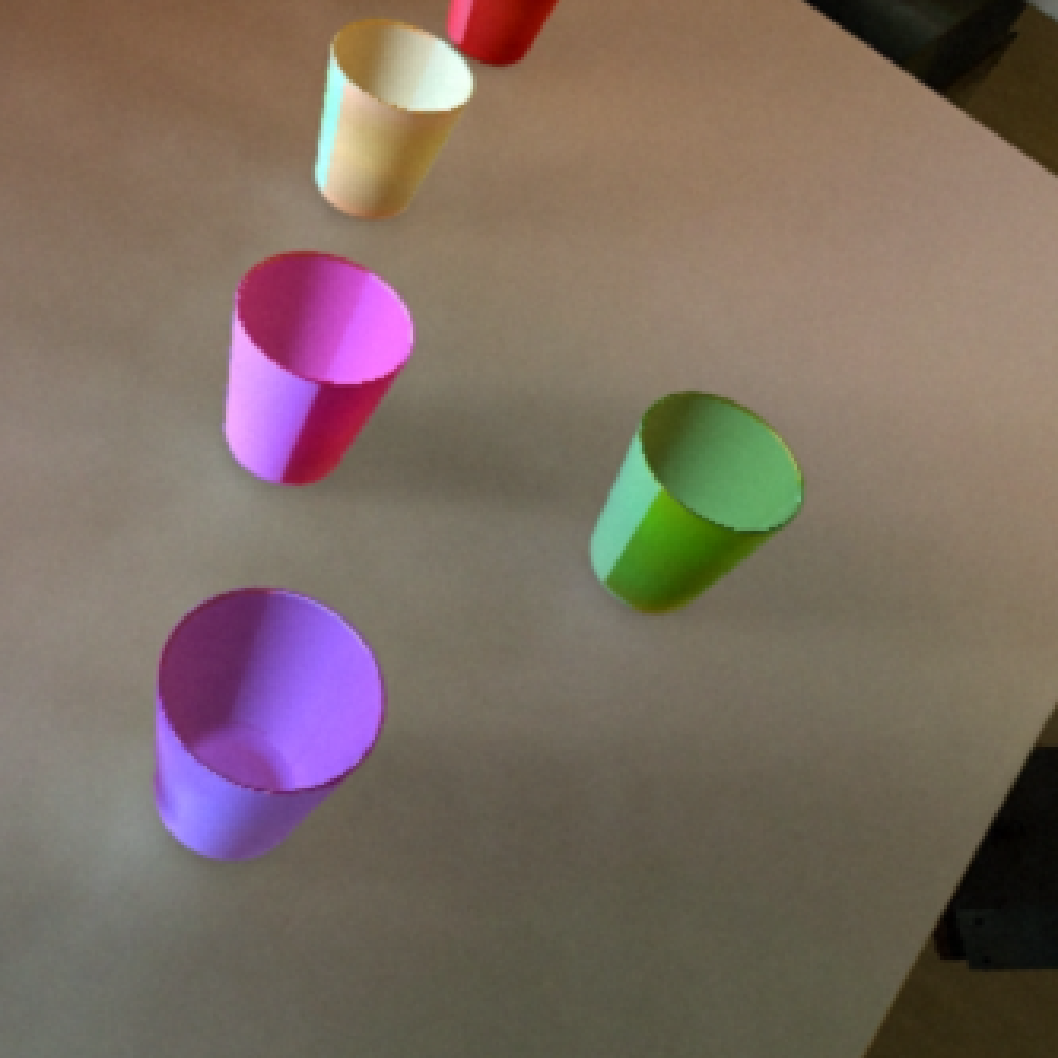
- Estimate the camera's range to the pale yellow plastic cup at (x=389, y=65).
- 0.714 m
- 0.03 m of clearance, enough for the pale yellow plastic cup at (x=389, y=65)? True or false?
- false
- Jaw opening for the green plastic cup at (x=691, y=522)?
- 0.069 m
